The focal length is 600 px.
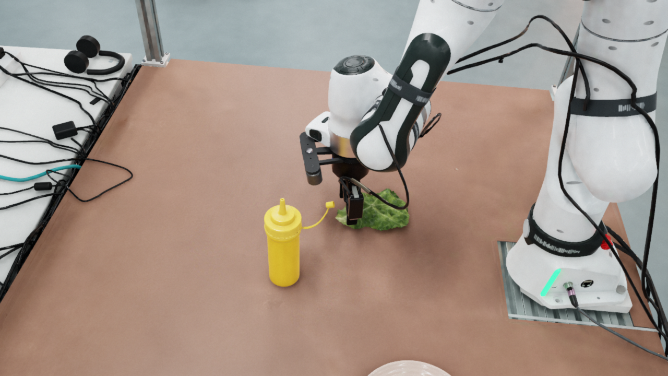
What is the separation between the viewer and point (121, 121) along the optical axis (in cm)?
149.9

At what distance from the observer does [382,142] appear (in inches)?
36.97

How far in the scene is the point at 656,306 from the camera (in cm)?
113.5

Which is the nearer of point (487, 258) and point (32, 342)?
point (32, 342)

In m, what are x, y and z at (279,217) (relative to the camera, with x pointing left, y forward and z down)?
(0.094, 1.042, 0.051)

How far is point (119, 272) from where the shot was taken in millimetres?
1159

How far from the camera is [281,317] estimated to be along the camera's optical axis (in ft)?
3.605

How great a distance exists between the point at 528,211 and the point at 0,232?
111.5 cm

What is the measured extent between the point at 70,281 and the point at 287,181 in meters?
0.492

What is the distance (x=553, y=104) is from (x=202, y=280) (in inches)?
41.34

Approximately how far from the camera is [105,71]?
64.87 inches

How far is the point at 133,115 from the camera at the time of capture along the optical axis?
152.0 cm

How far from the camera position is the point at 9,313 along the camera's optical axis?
108.2cm

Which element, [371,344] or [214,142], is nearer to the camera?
[371,344]

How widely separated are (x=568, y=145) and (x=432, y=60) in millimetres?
268

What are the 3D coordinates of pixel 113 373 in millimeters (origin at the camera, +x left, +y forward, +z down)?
(368, 1005, 310)

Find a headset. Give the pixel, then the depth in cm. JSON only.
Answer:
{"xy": [87, 47], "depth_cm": 169.5}

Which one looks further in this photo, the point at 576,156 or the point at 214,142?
the point at 214,142

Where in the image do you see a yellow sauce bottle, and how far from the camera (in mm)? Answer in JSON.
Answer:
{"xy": [279, 264], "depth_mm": 1102}

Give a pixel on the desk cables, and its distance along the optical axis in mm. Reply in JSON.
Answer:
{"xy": [60, 129], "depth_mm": 1442}
